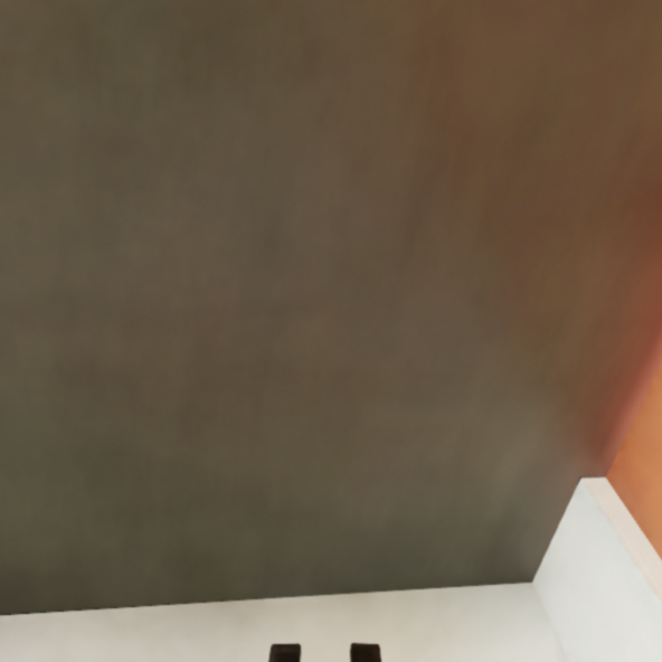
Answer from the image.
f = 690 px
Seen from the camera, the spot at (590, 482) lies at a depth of 0.454 meters.
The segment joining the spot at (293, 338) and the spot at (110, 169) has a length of 0.122 meters.
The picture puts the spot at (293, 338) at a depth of 0.348 meters.
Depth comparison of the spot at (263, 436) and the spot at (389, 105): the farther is the spot at (263, 436).
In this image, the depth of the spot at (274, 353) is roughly 0.351 meters.
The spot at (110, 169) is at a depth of 0.279 meters.
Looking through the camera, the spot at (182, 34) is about 0.252 meters away.
